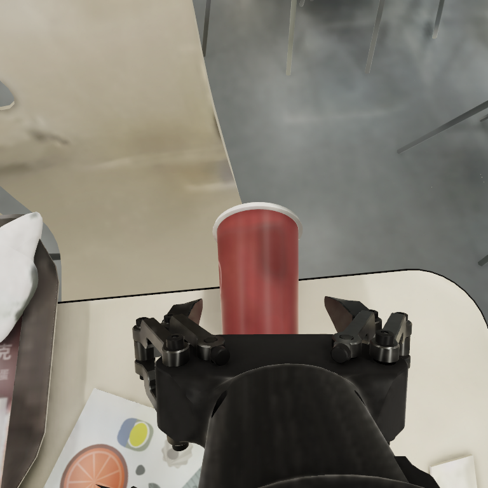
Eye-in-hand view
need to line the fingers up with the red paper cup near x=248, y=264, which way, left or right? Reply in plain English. Should be left.
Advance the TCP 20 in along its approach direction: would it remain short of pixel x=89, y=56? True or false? false
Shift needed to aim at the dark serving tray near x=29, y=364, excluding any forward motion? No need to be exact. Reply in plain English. Move 8 in to the left and 3 in down.
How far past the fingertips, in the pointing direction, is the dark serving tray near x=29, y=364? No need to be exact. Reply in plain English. About 2 in, forward only.
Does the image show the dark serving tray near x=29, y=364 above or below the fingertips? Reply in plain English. In the image, the dark serving tray near x=29, y=364 is below the fingertips.
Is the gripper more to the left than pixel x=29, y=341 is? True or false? false
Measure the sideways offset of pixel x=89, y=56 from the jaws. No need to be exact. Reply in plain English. Estimate: 8 in to the left.
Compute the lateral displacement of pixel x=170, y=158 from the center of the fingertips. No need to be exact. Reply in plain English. Roughly 6 in to the left.
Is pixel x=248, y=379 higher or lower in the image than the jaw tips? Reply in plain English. Pixel x=248, y=379 is lower in the image.
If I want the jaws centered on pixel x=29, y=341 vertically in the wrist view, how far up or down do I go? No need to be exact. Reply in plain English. Offset is 2 in down.
